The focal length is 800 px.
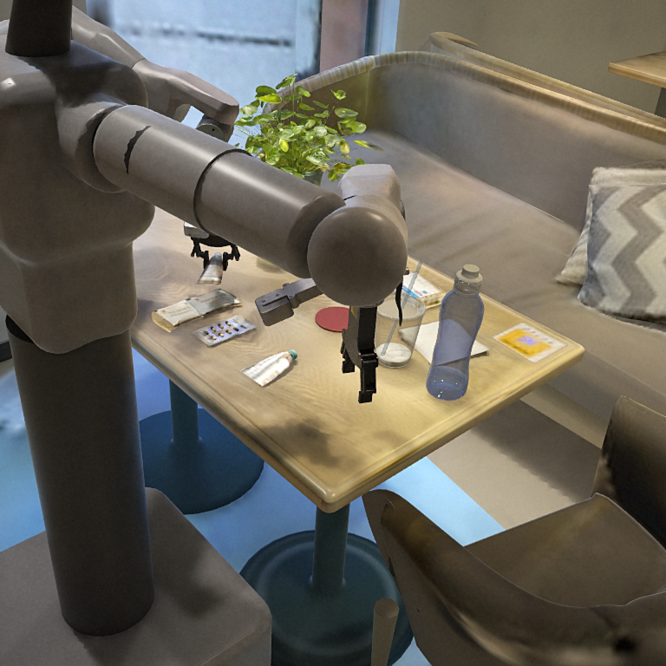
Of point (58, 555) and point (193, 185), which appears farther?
point (58, 555)

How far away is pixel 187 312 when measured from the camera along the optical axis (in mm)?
1495

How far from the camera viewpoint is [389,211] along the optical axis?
2.446 ft

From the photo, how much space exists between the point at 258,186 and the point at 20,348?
1.808 feet

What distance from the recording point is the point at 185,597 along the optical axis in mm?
1500

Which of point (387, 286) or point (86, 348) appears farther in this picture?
point (86, 348)

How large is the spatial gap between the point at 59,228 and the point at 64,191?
1.81 inches

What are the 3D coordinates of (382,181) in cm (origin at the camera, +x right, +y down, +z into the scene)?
(5.7, -17.2, 90.9)

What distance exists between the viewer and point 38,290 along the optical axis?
3.363 ft

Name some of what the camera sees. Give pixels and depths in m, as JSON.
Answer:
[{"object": "translucent blue water bottle", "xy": [442, 374], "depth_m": 1.289}, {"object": "small squeeze tube", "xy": [213, 270], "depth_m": 1.522}, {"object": "curved rectangular packet", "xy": [202, 302], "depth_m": 1.537}, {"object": "green plant", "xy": [300, 153], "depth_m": 1.891}]

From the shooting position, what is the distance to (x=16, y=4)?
0.93 metres

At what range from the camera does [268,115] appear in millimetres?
1759

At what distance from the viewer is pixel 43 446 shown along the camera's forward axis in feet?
3.92

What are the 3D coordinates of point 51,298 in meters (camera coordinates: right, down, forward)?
(-0.363, -0.044, 1.032)

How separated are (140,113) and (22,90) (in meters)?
0.14

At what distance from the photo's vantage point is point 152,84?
4.449ft

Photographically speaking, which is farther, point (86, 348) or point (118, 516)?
point (118, 516)

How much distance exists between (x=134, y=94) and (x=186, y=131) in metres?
0.18
